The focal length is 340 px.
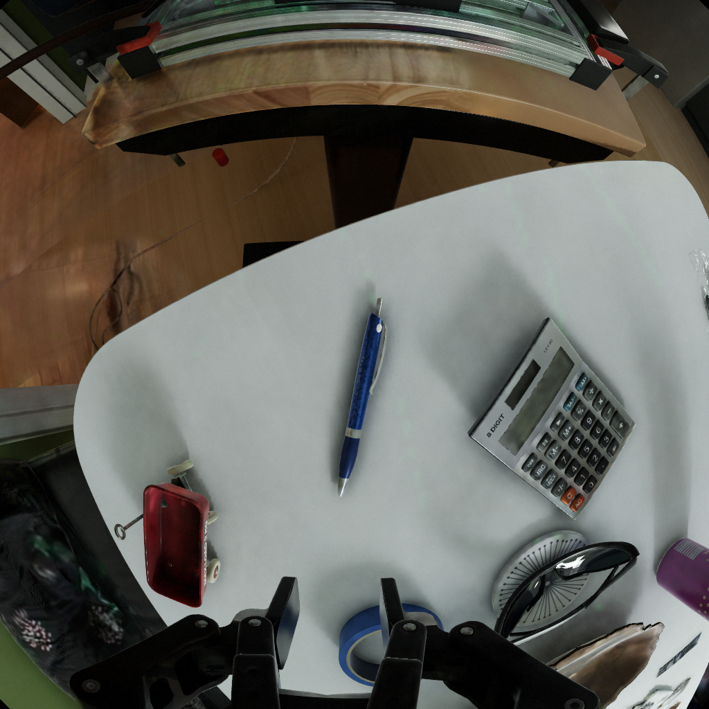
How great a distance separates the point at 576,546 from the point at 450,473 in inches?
5.81

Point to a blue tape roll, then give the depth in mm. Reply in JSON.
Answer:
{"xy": [347, 640], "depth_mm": 203}

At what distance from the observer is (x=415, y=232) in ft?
0.777

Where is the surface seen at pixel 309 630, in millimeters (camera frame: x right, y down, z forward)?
(-39, 241, 228)

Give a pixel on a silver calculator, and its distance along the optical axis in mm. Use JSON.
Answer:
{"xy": [553, 433], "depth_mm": 216}

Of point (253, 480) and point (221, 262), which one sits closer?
point (253, 480)

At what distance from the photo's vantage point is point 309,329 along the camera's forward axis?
235mm

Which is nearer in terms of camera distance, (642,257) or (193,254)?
(642,257)

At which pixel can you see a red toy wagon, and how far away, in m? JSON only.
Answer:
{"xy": [183, 543], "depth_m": 0.207}

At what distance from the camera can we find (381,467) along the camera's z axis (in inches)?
9.14

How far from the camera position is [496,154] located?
987mm

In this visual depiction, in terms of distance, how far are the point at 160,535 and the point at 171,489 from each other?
0.178ft

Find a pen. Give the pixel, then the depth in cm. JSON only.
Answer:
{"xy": [373, 322], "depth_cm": 22.4}

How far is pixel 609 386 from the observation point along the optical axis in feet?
0.761

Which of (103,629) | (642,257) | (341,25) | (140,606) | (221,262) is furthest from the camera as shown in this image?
(221,262)

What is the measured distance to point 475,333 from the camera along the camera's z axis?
0.234 meters

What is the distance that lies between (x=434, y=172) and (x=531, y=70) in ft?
2.700

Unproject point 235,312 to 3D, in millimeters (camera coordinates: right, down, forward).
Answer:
(-87, -30, 236)

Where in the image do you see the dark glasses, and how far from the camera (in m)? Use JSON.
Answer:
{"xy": [572, 562], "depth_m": 0.215}

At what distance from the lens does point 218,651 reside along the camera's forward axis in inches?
2.99

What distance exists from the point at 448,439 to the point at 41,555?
0.642 meters

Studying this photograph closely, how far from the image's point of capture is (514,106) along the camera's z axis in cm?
23.2
